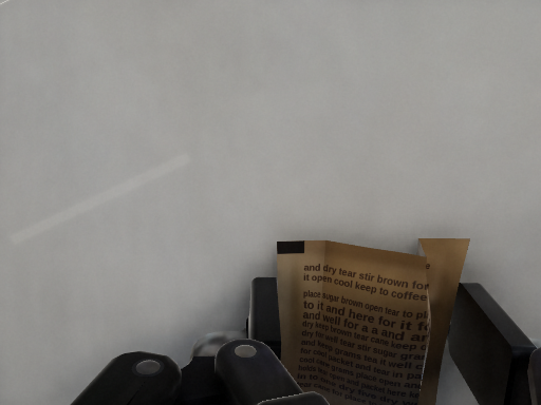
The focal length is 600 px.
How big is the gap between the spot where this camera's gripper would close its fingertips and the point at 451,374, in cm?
3.5

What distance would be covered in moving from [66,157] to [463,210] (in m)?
0.105

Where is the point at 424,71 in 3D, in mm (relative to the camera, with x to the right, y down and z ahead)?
(38, -33, 150)

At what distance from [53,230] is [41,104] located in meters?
0.033

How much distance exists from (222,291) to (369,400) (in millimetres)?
49

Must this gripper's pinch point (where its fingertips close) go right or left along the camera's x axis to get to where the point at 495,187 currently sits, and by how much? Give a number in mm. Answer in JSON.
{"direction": "right", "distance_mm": 34}

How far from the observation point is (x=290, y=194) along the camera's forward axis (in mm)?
158

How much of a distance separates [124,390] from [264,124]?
75 millimetres

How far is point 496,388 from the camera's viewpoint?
13.5 cm

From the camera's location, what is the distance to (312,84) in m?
0.150

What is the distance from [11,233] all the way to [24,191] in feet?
0.041

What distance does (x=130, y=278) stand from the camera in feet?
0.533

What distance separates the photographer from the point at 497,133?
0.509 ft

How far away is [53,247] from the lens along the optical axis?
0.159 metres

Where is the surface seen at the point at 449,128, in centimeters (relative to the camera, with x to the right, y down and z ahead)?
(4.6, -1.9, 15.4)

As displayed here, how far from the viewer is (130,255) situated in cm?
16.1

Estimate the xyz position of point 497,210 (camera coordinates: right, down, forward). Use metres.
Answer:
(0.061, 0.002, 0.161)

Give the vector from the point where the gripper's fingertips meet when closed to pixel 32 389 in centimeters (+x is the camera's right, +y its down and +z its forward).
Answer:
(-9.3, 2.4, 0.2)

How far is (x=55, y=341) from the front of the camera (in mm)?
167

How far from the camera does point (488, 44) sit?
14.9 centimetres

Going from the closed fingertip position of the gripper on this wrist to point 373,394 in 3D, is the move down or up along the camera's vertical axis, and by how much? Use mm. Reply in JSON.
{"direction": "down", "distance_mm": 21}

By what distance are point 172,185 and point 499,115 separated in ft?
0.281
